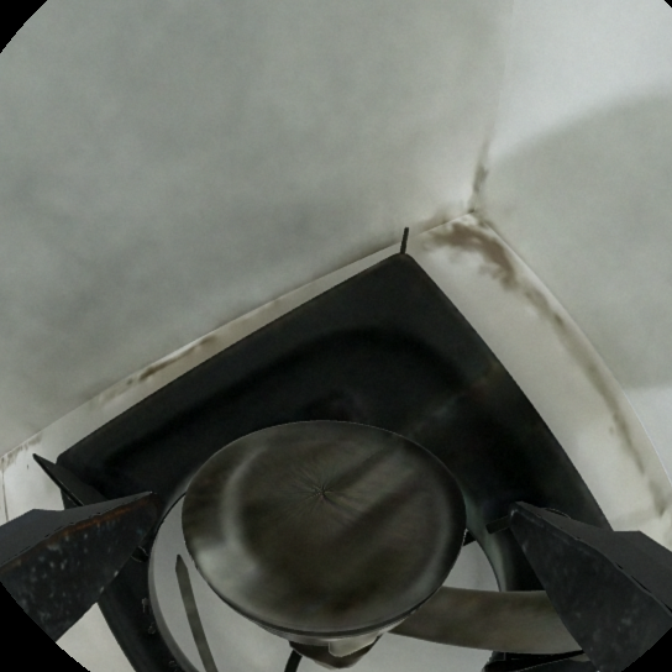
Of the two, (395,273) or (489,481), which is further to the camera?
(395,273)

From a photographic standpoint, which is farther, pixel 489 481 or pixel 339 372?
pixel 339 372

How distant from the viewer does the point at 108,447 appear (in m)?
0.109

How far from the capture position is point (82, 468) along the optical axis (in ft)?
0.344

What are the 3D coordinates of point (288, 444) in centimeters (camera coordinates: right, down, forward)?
(-1.5, 3.4, 9.1)

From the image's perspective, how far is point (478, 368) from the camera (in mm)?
103

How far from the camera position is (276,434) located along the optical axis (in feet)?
0.309

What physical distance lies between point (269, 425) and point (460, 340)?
80 mm

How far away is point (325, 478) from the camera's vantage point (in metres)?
0.074

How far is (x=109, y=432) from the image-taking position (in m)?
0.112

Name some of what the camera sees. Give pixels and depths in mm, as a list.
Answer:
- black handled screwdriver (180,568): 81 mm
- thin black cable (298,657): 68 mm

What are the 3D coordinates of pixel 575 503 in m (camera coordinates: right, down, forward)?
(0.084, 0.063, 0.074)

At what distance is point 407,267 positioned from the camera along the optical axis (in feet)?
0.416

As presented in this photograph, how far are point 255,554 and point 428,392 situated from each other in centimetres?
8.4

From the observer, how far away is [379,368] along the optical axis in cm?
11.9

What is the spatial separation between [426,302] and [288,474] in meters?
0.083

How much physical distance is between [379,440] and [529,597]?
7.3cm

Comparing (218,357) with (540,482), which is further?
(218,357)
